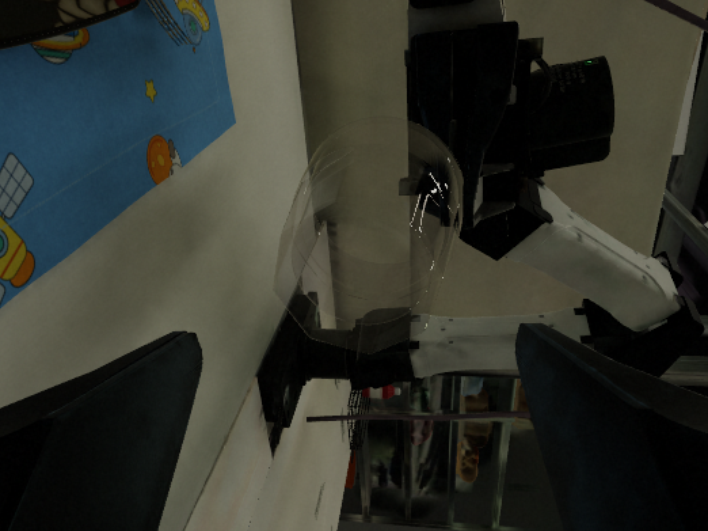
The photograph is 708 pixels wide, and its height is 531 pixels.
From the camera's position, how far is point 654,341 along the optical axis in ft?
1.639

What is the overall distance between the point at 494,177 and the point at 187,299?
24.3 cm

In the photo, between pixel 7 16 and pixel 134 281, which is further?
pixel 134 281

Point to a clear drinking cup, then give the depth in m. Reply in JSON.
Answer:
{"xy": [377, 189], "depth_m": 0.194}

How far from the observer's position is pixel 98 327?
296 millimetres

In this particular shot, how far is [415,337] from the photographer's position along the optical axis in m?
0.595

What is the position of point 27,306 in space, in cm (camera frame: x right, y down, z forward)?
(-15.2, 1.9, 24.5)

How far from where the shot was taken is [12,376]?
237 mm

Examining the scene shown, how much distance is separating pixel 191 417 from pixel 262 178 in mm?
270

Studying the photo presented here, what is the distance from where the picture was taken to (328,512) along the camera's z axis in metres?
0.982

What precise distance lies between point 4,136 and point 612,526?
0.261 metres

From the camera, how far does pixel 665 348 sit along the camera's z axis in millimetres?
505

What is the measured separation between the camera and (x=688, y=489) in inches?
2.84

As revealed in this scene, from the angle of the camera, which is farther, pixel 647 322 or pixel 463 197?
pixel 647 322

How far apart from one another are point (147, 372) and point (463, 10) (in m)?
0.287

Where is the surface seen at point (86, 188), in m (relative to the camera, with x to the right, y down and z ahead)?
(-0.143, -0.041, 0.283)

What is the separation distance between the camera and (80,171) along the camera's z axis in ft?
0.914

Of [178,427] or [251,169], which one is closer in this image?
[178,427]
